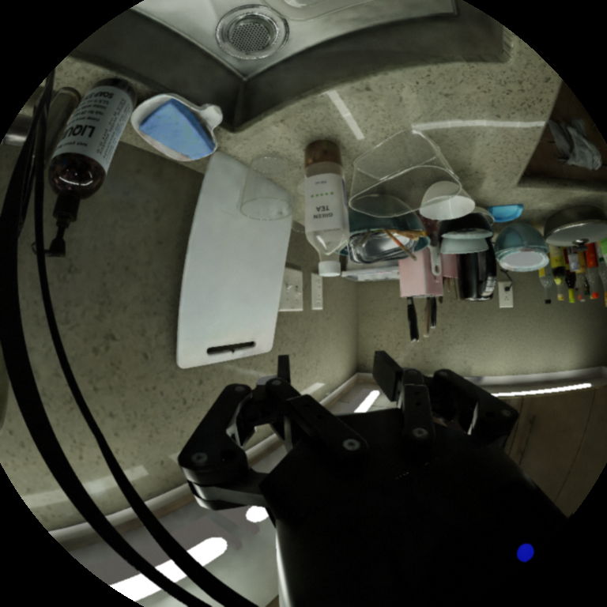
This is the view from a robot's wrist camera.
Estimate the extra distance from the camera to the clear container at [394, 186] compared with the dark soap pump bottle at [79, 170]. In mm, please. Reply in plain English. The extra depth of the clear container at [394, 186] over the dark soap pump bottle at [79, 170] is 287 mm.
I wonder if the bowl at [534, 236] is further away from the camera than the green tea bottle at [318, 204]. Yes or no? yes
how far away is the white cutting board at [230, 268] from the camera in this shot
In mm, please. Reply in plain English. Along the camera's viewing axis, the white cutting board at [230, 268] is 398 mm out.
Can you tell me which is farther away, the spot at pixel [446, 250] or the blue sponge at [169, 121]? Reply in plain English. In this photo, of the spot at pixel [446, 250] and the blue sponge at [169, 121], the more distant one is the spot at pixel [446, 250].
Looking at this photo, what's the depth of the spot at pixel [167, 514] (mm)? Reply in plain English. From where the picture was taken, the spot at pixel [167, 514] is about 255 mm away.
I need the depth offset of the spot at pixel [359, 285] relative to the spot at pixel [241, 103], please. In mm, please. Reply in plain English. The range offset of the spot at pixel [359, 285] beyond the spot at pixel [241, 103] is 881 mm.
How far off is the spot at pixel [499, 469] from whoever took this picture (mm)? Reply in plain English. From where the picture was taken, the spot at pixel [499, 469] is about 28 mm away.
